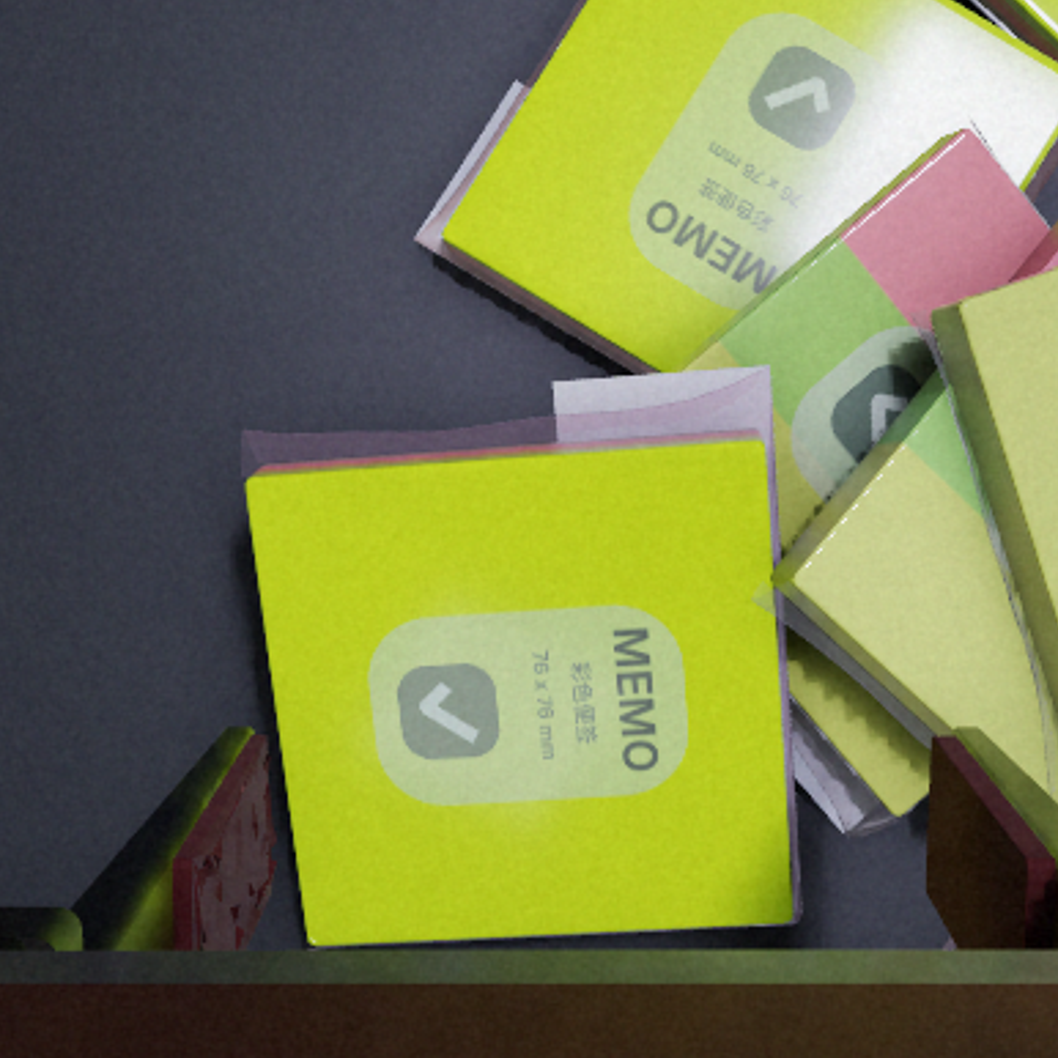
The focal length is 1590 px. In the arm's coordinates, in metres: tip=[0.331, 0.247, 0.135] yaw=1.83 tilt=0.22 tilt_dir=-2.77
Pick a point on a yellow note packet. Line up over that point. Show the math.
Yellow note packet: pixel (448, 694)
Spot straight below the gripper: (602, 777)
Offset right in the image ≈ -0.024 m
Offset up in the image ≈ 0.012 m
Image right, in the arm's axes = (cos(yaw), sin(yaw)) = (cos(1.83), sin(1.83)) = (-0.256, 0.967)
Image up, in the arm's axes = (-sin(yaw), cos(yaw)) = (-0.967, -0.256)
Move = offset right × image right + offset up × image up = -0.024 × (-0.256, 0.967) + 0.012 × (-0.967, -0.256) = (-0.005, -0.026) m
Target = tip + move = (0.331, 0.247) + (-0.005, -0.026) = (0.326, 0.221) m
Distance to move = √((-0.005)² + (-0.026)²) = 0.026 m
Lined up to begin with (within 0.02 m)? 0.026 ≥ 0.02, so no
